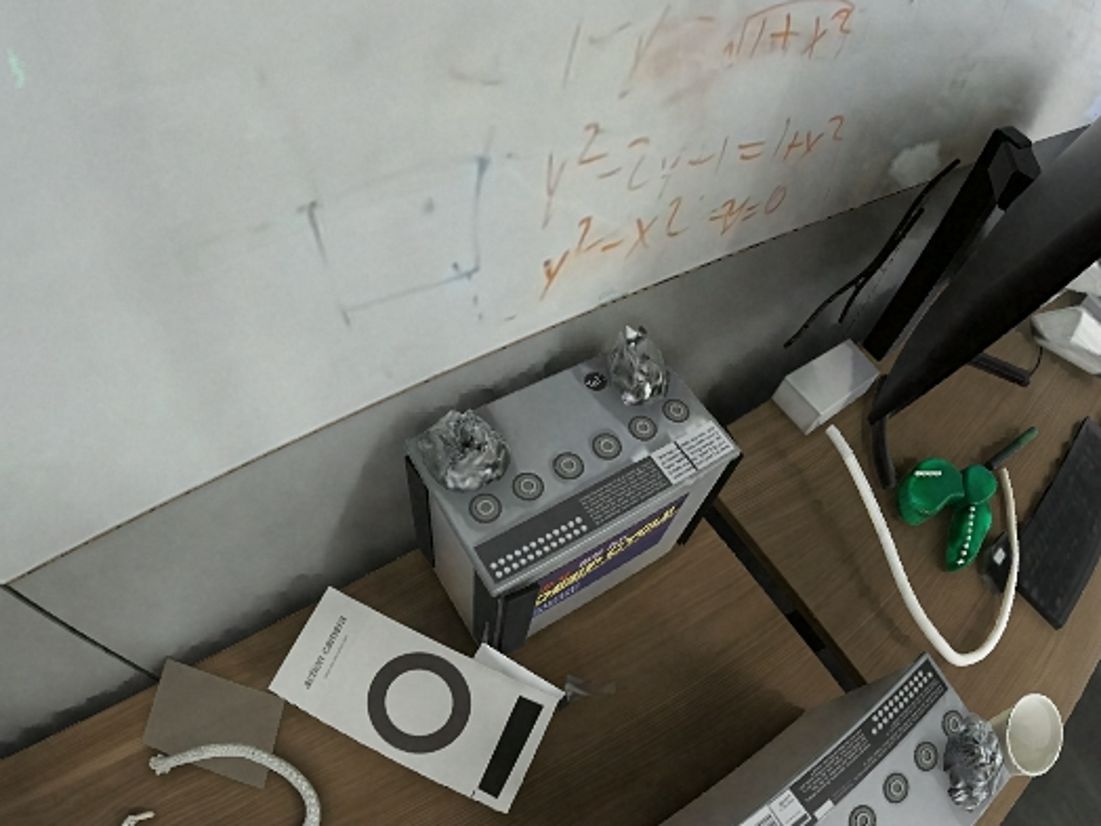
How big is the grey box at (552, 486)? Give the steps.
Physical span ≈ 28.2 cm
Edges: (430, 564), (696, 397)
Span in pixels = √((696 - 430)² + (564 - 397)²) = 314 px
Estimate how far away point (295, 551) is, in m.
0.56
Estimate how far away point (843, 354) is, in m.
0.80
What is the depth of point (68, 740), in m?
0.48
